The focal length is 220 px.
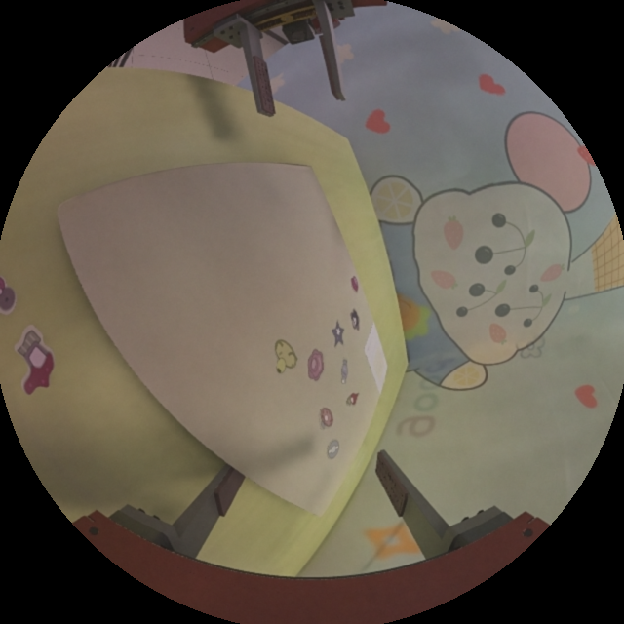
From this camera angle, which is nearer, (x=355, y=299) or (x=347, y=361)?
(x=347, y=361)

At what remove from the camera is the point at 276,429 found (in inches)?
5.32

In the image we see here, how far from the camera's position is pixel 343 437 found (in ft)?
0.67

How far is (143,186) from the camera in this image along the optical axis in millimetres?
76

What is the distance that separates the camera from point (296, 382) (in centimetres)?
15.7

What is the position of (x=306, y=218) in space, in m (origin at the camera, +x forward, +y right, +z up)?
(0.194, -0.005, 0.087)

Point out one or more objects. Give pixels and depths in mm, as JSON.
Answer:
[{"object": "small yellow sticker", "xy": [288, 361], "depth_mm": 152}, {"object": "pink wavy-edged sticker", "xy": [319, 358], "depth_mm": 182}, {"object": "sticker sheet", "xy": [205, 333], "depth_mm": 104}]

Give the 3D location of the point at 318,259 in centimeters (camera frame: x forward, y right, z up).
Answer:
(20.0, 0.6, 4.8)

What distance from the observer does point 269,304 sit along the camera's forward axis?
144mm

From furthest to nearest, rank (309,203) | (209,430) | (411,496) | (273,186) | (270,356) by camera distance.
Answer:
1. (309,203)
2. (273,186)
3. (270,356)
4. (209,430)
5. (411,496)

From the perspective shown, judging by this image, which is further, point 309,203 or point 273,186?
point 309,203

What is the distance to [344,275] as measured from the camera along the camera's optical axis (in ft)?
0.80

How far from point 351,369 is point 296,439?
102 millimetres

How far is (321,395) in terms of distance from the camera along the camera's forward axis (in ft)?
0.59

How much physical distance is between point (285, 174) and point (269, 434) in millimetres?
215

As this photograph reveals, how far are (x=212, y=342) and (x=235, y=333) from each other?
16 mm

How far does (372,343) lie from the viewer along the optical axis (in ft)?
0.95

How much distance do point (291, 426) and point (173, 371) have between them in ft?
0.31
